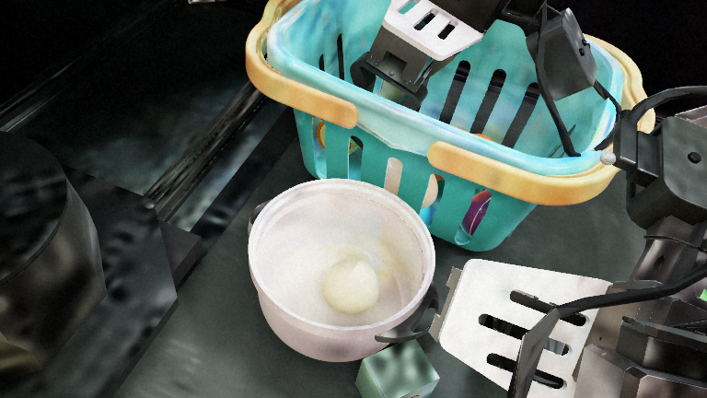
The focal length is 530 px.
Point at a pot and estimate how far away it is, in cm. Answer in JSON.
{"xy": [399, 248], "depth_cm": 38.4}
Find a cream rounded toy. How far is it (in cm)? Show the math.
Pixel: (360, 294)
Opposite edges: (321, 286), (379, 286)
Span in pixels = 379 − 321 = 58 px
Actual span ≈ 4.1 cm
Distance from the camera = focal length × actual span / span in pixels = 530 × 4.1 / 58 = 37.5 cm
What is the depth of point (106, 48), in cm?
52.0
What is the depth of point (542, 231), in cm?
44.8
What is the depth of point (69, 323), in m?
0.30
